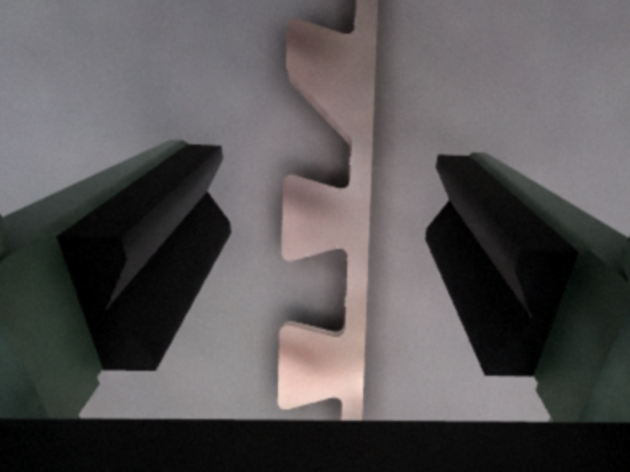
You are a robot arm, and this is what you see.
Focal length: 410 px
1. What's the offset between my fingertips and the pink foam edge strip at x=335, y=217, per axis of my own frame?
Right by 0.0 inches / down by 0.6 inches / forward by 0.8 inches
2. how far is the hand from the surface at x=304, y=39 at the finger tips
1: 1.5 inches
2: 2.2 inches
2
3. State the distance between the gripper fingertips and the surface at x=335, y=101.
1: 3.1 inches
2: 1.6 inches
2
4. How far does the hand have to reach forward to get level with the surface at x=331, y=206?
1: 1.7 inches
2: 0.5 inches
3: 0.3 inches
4: 0.9 inches
4
